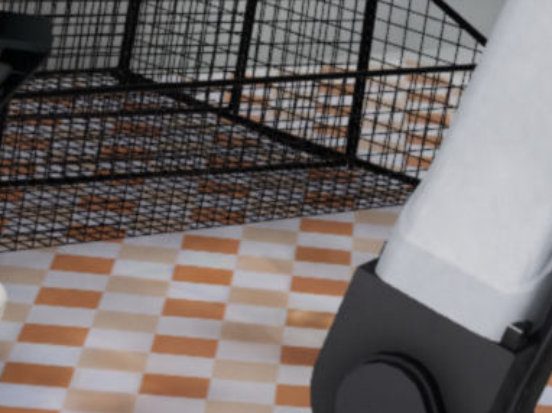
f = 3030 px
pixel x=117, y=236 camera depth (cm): 155.1
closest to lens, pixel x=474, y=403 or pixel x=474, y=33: pixel x=474, y=403
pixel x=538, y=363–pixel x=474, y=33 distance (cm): 77.7
